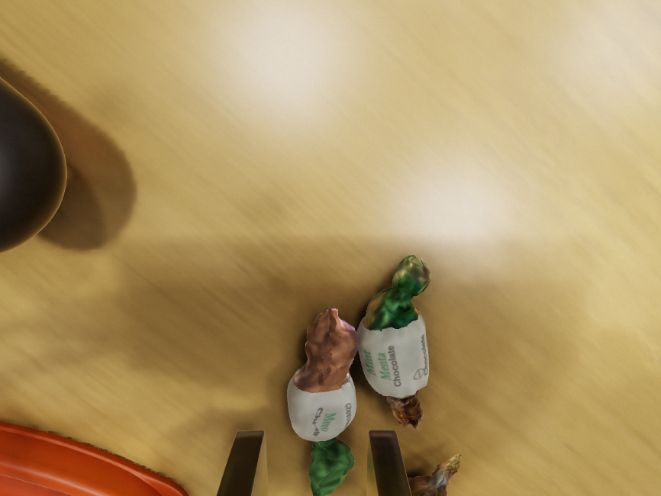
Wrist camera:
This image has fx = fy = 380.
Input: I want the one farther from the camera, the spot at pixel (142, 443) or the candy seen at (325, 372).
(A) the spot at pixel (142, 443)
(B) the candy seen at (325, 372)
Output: A
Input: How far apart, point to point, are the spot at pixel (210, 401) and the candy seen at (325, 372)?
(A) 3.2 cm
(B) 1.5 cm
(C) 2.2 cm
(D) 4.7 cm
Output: D
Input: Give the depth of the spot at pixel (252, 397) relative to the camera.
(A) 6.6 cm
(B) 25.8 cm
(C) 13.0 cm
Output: C
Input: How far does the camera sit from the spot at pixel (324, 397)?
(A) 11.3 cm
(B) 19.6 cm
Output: A
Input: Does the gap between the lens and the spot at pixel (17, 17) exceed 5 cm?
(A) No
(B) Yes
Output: B
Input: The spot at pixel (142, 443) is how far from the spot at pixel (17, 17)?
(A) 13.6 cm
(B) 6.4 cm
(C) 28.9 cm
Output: A
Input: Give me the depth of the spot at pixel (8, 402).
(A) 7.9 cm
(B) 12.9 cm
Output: B
